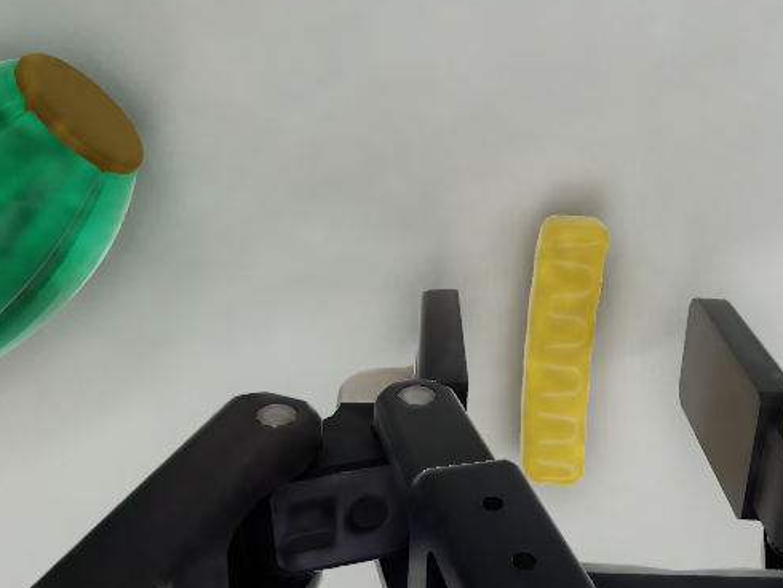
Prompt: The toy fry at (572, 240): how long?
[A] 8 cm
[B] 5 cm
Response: [B] 5 cm

